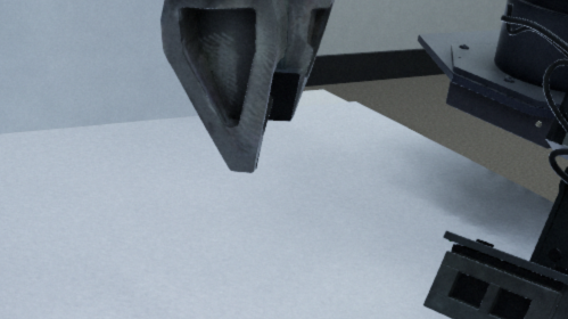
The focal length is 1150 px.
The depth at point (189,248) is 71.9cm.
distance from point (189,248) to point (202,182) is roughly 11.4cm
The distance from the camera to point (429,278) is 72.9cm.
In the real scene, point (13,9) and point (279,242) are separated by 26.1cm, point to point.
Measured from the camera, point (131,19) is 89.0cm away.
The direct distance between point (131,19) and point (429,278) works out to 32.2cm.
Relative to the camera, point (202,182) sits at a depth of 82.5cm.
The camera is separated from point (279,242) by 74.8cm.
